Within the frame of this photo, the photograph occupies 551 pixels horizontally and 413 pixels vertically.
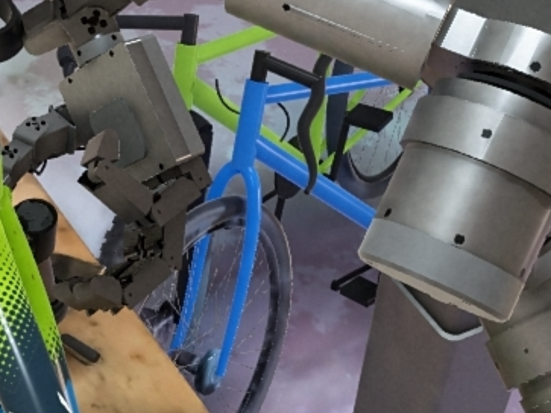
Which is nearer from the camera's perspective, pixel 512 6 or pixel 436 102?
pixel 436 102

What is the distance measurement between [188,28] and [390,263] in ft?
5.359

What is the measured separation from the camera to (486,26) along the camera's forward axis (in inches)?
17.50

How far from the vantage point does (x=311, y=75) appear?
1953 mm

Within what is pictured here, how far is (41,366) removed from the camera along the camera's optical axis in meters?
0.629

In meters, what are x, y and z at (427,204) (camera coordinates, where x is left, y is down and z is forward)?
(-0.059, -0.001, 0.430)

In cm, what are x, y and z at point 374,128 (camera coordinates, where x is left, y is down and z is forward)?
(-21.8, -17.4, 245.5)

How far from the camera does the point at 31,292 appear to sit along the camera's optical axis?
0.682 metres

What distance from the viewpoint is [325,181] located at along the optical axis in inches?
85.66

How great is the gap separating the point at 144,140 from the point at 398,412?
0.668 m

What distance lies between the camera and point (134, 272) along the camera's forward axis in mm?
809

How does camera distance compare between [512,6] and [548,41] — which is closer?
[548,41]

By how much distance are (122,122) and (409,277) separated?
1.458 ft

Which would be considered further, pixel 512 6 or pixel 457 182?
pixel 512 6

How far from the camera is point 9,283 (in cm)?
64.4

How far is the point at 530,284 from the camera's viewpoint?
2.003ft

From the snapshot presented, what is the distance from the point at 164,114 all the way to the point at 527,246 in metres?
0.435
